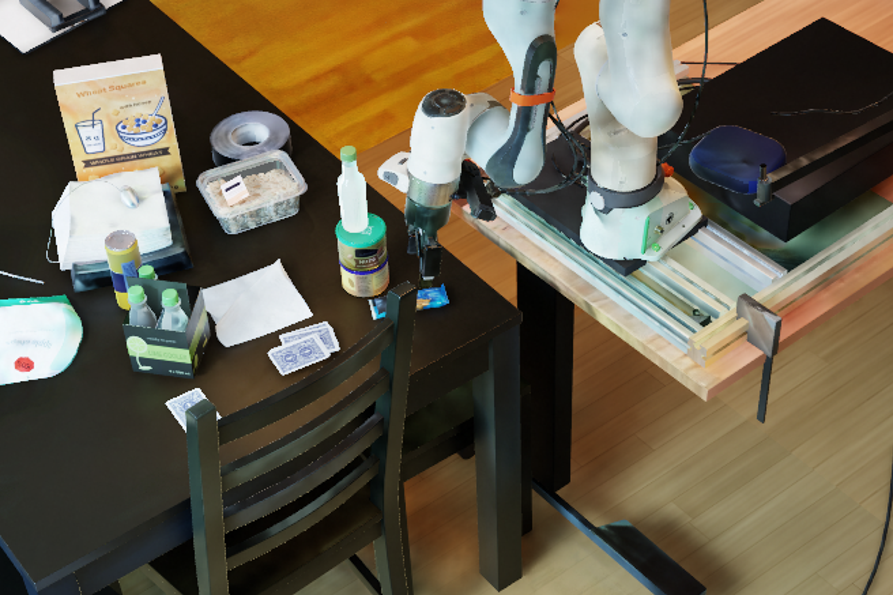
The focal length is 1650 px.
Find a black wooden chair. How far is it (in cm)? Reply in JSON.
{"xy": [207, 580], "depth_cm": 268.8}
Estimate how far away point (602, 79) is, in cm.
266.9
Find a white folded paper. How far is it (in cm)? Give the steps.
Location: (278, 301)
Edge pixels: (213, 320), (295, 287)
Span in the image = √((295 - 213)² + (320 - 287)²) = 88 px
True span ≈ 15.7 cm
Depth = focal length · true span / span in the image = 1650 · 15.7 / 88 = 294.4 cm
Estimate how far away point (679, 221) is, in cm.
293.1
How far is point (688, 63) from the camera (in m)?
3.399
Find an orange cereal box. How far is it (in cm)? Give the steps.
Location: (95, 97)
Edge pixels: (68, 140), (172, 120)
Span in the image = √((172 - 68)² + (140 - 120)²) = 106 px
True span ≈ 19.5 cm
Depth = focal length · true span / span in the image = 1650 · 19.5 / 106 = 303.5 cm
